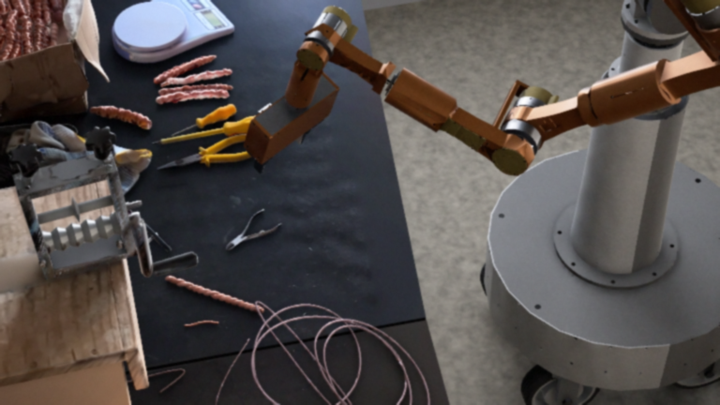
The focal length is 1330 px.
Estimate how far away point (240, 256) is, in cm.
218.3
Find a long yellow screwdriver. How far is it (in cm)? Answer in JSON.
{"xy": [242, 124], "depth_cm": 236.0}
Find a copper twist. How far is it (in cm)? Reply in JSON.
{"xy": [11, 36], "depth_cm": 232.7}
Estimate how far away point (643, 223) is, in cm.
255.5
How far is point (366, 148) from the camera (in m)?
2.347
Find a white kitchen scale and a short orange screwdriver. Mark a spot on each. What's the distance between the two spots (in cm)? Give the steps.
White kitchen scale: at (203, 21), depth ≈ 255.3 cm
Short orange screwdriver: at (229, 112), depth ≈ 239.2 cm
Difference in the image plane ≈ 19.6 cm
Depth difference = 255.3 - 239.2 = 16.1 cm
Total distance = sqrt(difference in the image plane^2 + depth difference^2) = sqrt(19.6^2 + 16.1^2) = 25.4 cm
